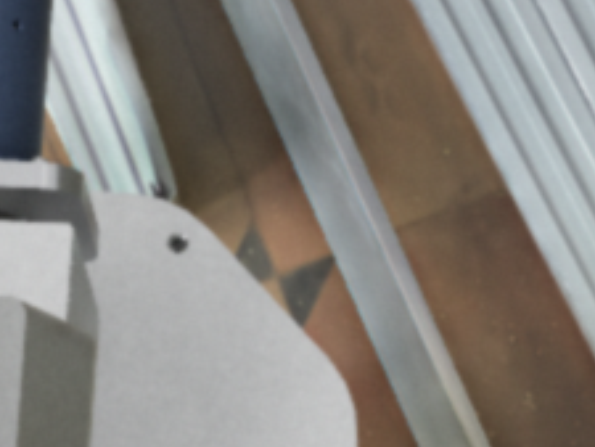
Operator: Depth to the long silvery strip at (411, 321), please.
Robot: 4.46m
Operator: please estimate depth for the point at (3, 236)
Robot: 3.71m
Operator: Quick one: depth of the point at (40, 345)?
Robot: 3.51m
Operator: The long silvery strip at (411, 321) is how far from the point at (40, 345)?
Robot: 0.98m
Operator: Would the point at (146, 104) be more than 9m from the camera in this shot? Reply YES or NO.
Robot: NO
